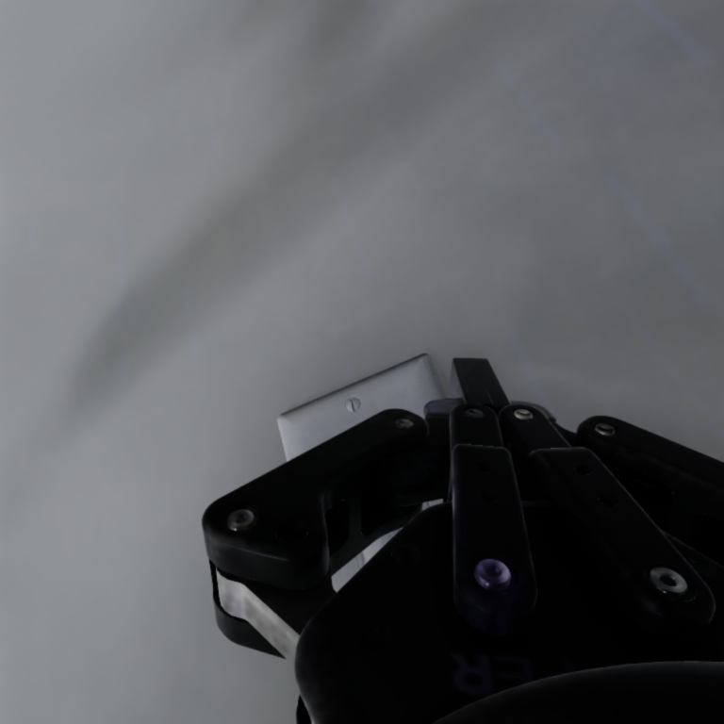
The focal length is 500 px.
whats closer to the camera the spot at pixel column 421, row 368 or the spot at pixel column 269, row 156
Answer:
The spot at pixel column 421, row 368, I think.
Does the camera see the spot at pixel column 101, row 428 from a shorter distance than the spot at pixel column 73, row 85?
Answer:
yes
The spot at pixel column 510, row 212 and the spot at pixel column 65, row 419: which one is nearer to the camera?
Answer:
The spot at pixel column 510, row 212 is closest.
